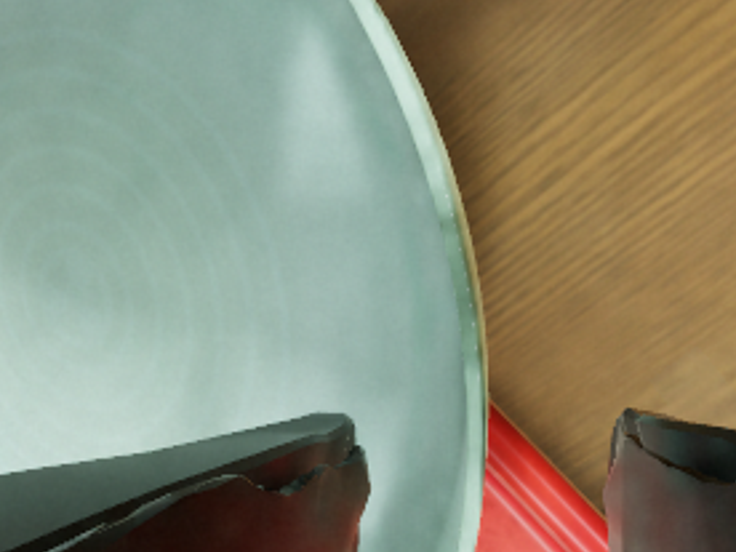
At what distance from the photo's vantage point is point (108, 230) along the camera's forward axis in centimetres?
13.7

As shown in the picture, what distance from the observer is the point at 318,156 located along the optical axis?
0.360ft

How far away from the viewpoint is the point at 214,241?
0.124 meters

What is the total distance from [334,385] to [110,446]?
5.7cm

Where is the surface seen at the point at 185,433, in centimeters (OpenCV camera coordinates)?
(-3.2, 2.8, 13.9)

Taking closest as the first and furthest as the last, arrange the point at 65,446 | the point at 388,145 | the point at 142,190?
1. the point at 388,145
2. the point at 142,190
3. the point at 65,446

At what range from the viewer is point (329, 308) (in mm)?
115

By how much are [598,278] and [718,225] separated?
0.021 m

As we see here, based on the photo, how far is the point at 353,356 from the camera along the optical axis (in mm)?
115

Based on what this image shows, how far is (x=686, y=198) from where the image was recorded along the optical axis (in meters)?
0.109

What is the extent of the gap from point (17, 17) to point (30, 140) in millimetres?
22

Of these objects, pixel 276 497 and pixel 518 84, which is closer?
pixel 276 497

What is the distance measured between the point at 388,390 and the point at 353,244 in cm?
2.3

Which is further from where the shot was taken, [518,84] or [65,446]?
[65,446]

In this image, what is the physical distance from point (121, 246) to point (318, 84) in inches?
2.06

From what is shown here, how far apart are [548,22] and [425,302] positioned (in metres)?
0.052

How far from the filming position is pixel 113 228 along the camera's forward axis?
0.447 feet

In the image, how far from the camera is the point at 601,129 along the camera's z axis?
11.4cm

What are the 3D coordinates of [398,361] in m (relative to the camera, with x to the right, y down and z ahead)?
(0.005, 0.013, 0.111)

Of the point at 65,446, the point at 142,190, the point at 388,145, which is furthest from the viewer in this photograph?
the point at 65,446

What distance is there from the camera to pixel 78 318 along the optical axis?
0.482 ft

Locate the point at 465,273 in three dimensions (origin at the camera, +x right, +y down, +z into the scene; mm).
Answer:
(11, 0, 79)

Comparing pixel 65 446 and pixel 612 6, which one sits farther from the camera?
pixel 65 446
